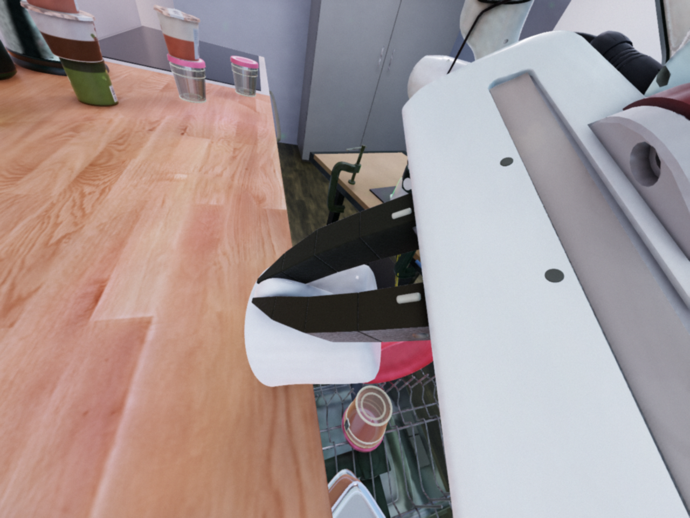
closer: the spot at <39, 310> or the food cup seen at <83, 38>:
the spot at <39, 310>
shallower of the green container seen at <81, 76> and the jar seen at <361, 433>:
the jar
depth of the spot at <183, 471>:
17.4 cm
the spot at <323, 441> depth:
72.7 cm
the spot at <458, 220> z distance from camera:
8.6 cm
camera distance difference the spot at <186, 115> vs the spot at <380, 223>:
47.6 cm
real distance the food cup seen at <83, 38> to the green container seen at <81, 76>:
6.9 cm
